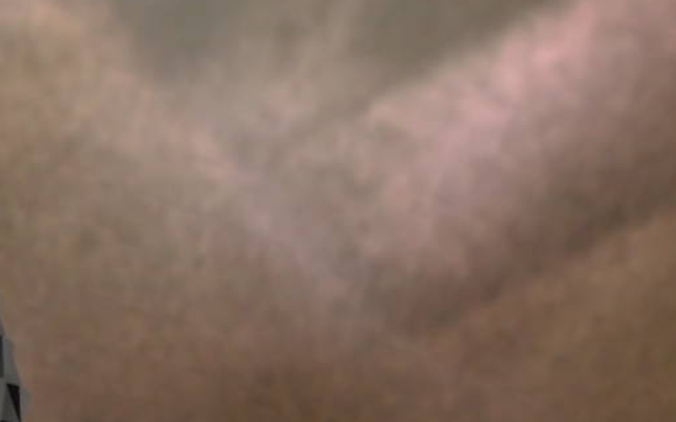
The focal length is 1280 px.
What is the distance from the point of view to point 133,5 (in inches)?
8.07

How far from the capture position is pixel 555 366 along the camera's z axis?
21.4 cm

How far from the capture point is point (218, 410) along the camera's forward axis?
0.229m

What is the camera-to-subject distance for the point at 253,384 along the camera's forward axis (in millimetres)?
226

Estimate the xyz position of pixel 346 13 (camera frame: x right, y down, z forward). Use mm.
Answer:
(2, -30, 199)

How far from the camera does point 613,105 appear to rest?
196 millimetres

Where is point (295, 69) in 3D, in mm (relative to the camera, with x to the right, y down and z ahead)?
(-6, -22, 204)

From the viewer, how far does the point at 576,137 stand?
0.199 meters

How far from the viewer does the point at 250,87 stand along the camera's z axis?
0.677 feet

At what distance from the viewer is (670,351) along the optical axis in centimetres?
20.9

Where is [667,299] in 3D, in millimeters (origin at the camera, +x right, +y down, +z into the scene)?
(54, 14, 206)

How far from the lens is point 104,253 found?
0.222 meters
